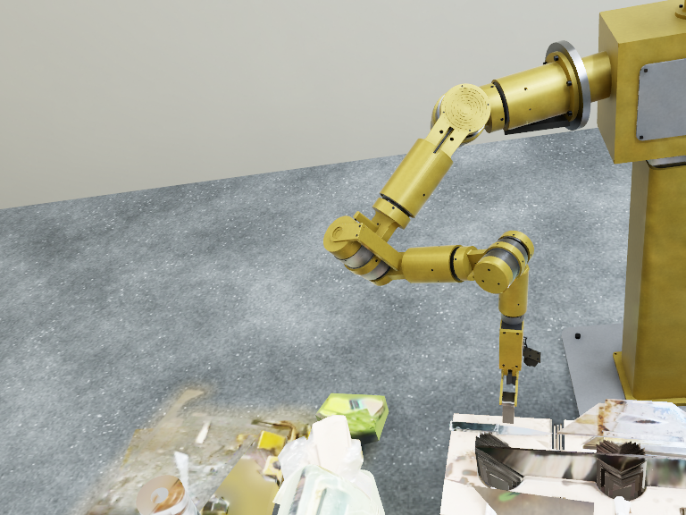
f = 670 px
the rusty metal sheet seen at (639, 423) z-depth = 1.30 m.
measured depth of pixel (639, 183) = 1.44 m.
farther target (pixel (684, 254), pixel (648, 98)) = Pixel (684, 254).
